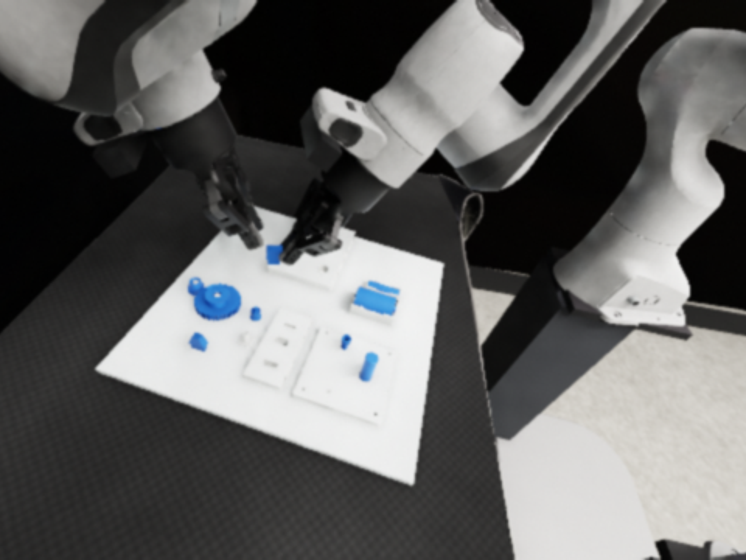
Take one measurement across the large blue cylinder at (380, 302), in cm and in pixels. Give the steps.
Actual span ≈ 5.8 cm
Opposite edges: (356, 295), (394, 307)
Apparent span = √((394 − 356)² + (307 − 295)²) = 40 px
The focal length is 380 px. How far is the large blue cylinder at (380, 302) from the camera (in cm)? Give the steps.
Distance = focal length × actual span / apparent span = 380 × 5.8 / 40 = 55.1 cm
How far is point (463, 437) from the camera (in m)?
0.452
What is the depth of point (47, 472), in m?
0.364
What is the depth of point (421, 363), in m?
0.513
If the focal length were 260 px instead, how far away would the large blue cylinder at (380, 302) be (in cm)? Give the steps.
Distance = focal length × actual span / apparent span = 260 × 5.8 / 40 = 37.7 cm
